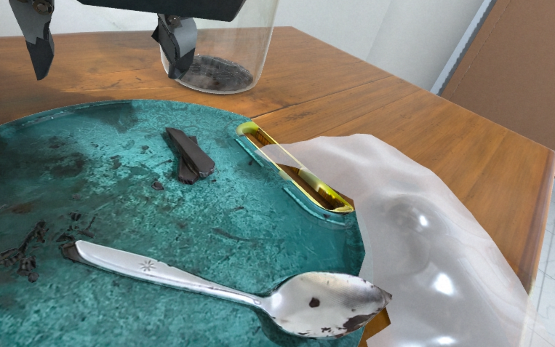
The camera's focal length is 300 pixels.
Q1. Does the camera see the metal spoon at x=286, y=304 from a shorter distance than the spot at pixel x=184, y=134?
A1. yep

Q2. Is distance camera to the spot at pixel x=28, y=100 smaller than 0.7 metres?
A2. yep

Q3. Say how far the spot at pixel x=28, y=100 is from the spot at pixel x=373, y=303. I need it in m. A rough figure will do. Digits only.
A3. 0.35

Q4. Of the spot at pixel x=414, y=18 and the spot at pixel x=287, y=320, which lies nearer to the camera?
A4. spot at pixel x=287, y=320

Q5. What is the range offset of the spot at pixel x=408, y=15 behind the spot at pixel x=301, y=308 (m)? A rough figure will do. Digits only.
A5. 1.12

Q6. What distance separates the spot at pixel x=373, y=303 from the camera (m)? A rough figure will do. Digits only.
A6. 0.16

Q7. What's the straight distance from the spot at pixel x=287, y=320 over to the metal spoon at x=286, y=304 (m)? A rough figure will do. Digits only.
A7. 0.01

